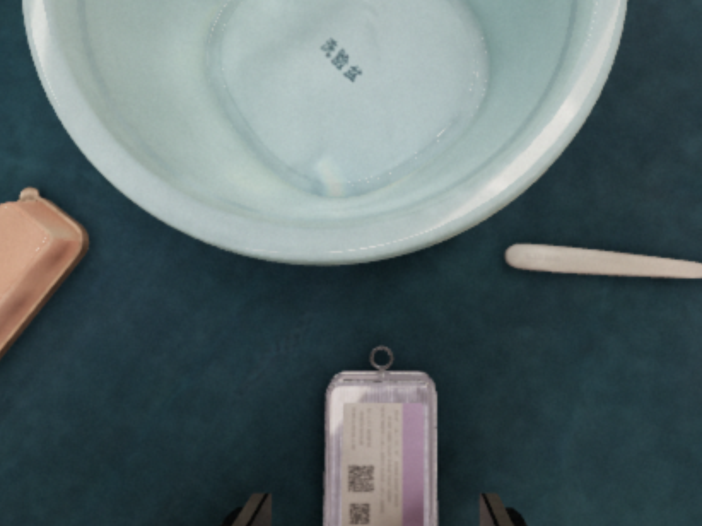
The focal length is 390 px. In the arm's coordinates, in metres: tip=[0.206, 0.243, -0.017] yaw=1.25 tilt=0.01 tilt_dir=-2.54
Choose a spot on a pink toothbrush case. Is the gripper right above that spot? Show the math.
Pink toothbrush case: at (19, 262)
Where the gripper would land: (378, 470)
Offset right in the image: about -0.196 m
Offset up in the image: about 0.108 m
Image right, in the arm's axes = (cos(yaw), sin(yaw)) = (cos(1.25), sin(1.25)) = (0.315, 0.949)
Image up, in the arm's axes = (-sin(yaw), cos(yaw)) = (-0.949, 0.315)
Move = offset right * image right + offset up * image up = -0.196 * (0.315, 0.949) + 0.108 * (-0.949, 0.315) = (-0.164, -0.152) m
Goal = tip + move = (0.206, 0.243) + (-0.164, -0.152) = (0.042, 0.091) m
Distance to move = sqrt((-0.164)^2 + (-0.152)^2) = 0.224 m
Lined up (within 0.02 m)? 0.224 >= 0.02, so no
